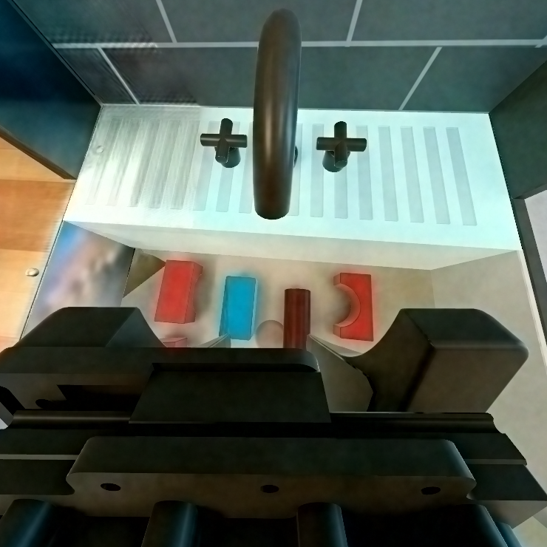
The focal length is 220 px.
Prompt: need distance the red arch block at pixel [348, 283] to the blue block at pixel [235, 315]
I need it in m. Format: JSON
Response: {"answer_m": 0.111}

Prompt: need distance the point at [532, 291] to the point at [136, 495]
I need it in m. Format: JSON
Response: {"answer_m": 0.224}

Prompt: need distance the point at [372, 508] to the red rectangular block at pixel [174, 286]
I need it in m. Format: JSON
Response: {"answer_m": 0.217}

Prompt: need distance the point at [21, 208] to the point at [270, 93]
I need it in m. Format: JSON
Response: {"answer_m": 0.234}

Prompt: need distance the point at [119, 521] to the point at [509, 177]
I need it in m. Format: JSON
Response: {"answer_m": 0.258}

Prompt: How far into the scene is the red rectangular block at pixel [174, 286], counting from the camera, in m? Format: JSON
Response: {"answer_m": 0.222}

